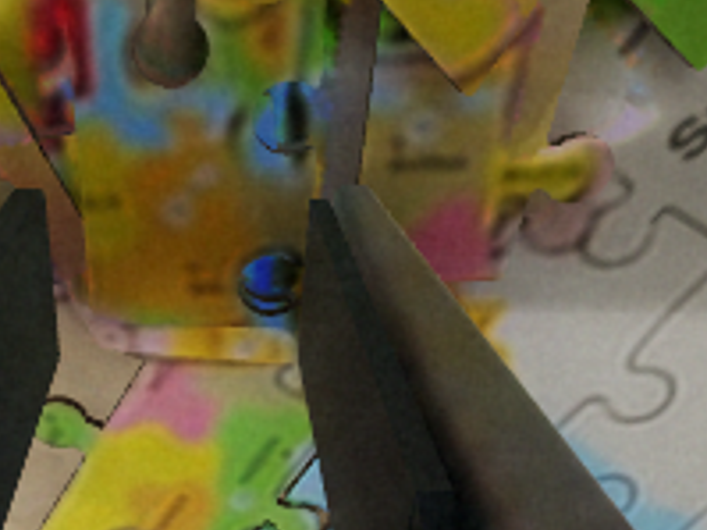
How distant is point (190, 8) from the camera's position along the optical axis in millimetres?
78

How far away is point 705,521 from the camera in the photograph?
129mm

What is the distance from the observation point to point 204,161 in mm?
81

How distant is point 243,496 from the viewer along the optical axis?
0.365ft

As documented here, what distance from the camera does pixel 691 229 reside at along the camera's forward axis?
0.337 ft

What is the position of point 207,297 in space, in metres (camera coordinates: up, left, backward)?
(-0.004, 0.019, -0.088)

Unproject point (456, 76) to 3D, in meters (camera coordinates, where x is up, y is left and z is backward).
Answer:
(0.021, -0.010, -0.082)

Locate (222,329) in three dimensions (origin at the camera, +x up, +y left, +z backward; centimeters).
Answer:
(-0.9, 1.9, -9.4)

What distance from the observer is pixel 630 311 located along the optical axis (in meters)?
0.11

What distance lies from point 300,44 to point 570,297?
5.2 centimetres

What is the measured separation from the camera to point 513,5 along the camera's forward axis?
0.08 m

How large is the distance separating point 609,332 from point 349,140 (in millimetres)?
47

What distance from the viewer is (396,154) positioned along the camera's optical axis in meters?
0.09

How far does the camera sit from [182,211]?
8.3cm
